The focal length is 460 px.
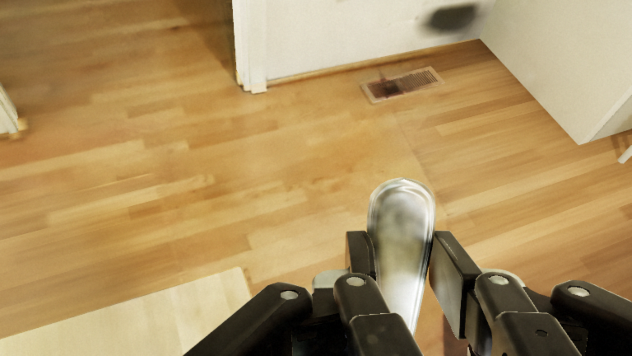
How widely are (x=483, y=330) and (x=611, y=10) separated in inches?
73.79

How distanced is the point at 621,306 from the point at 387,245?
0.07 metres

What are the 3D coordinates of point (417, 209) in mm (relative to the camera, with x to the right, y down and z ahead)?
(35, 11, 159)

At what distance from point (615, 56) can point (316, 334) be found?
6.236ft

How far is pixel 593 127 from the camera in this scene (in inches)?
69.73

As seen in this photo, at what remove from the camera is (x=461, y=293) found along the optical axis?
5.24 inches

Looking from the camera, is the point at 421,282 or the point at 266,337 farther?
the point at 421,282

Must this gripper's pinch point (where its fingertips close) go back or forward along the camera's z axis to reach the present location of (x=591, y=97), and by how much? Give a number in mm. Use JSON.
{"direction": "forward", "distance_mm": 1579}

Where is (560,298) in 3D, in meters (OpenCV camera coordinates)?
(0.062, 0.031, 0.116)

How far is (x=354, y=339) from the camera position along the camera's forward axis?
9.8cm

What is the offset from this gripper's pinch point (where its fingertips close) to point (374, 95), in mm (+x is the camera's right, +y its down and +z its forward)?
(215, -379, 1761)

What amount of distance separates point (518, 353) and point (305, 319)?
4.9 cm

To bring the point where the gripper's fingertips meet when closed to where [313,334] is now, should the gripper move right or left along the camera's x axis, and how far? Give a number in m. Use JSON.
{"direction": "left", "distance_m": 0.031}

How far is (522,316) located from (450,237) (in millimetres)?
60

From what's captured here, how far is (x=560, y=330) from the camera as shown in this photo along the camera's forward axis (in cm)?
9.5

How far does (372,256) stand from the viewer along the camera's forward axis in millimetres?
143

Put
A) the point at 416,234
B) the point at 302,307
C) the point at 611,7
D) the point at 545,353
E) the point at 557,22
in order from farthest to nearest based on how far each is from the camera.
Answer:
the point at 557,22
the point at 611,7
the point at 416,234
the point at 302,307
the point at 545,353

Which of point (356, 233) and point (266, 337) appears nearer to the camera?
point (266, 337)

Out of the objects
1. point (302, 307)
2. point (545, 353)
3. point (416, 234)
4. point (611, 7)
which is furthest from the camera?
point (611, 7)

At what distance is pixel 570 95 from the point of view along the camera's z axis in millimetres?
1831

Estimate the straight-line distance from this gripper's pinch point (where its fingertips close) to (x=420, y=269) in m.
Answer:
0.01

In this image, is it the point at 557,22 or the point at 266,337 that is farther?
the point at 557,22

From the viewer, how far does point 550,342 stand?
0.298 ft

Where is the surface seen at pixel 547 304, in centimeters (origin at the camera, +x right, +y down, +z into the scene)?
(6.2, 3.4, 12.2)

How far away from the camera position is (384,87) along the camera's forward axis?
6.443 feet

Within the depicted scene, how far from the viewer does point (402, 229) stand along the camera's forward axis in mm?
161
